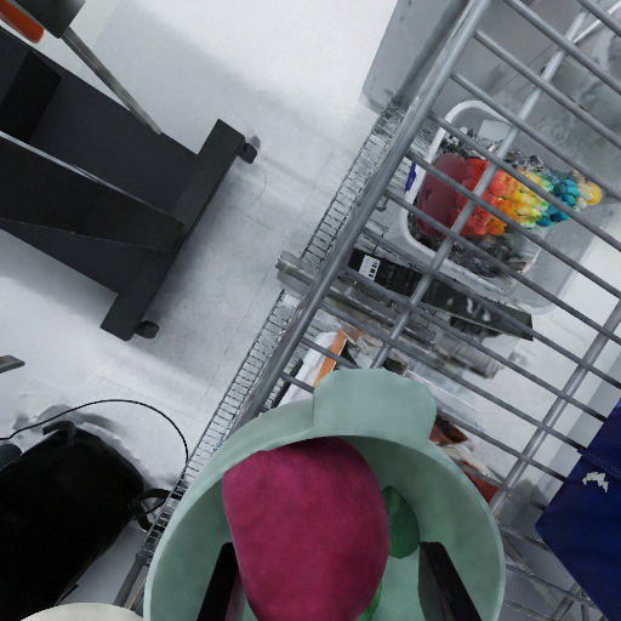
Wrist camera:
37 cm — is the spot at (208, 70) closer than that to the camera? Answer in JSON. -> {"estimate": false}
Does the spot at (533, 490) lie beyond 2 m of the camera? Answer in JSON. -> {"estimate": false}
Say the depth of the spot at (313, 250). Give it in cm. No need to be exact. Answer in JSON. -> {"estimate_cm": 85}
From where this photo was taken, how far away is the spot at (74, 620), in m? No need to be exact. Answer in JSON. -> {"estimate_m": 0.13}
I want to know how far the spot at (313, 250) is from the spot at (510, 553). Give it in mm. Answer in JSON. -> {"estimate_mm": 1220}
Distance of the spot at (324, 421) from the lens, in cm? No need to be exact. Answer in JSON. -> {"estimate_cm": 9}
